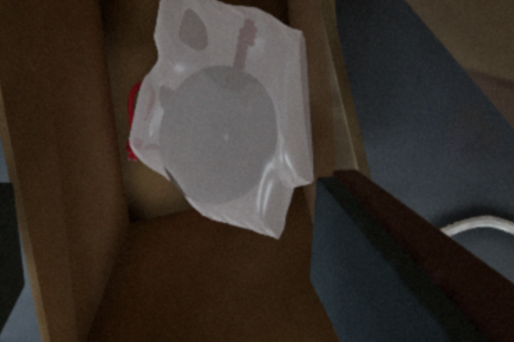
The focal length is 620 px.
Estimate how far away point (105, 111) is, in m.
0.259
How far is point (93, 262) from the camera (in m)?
0.218
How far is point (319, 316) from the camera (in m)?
0.191
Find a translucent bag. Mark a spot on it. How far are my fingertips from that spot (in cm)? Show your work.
Where the fingertips would meet: at (166, 226), depth ≈ 11.0 cm
Translucent bag: at (223, 136), depth ≈ 23.0 cm
Ahead = object depth - fingertip depth = 23.0 - 11.0 = 12.0 cm
Right of the fingertips ≈ 1.8 cm
Down from the fingertips ≈ -3.7 cm
Straight-line distance = sqrt(ahead^2 + right^2 + down^2) = sqrt(12.0^2 + 1.8^2 + (-3.7)^2) = 12.7 cm
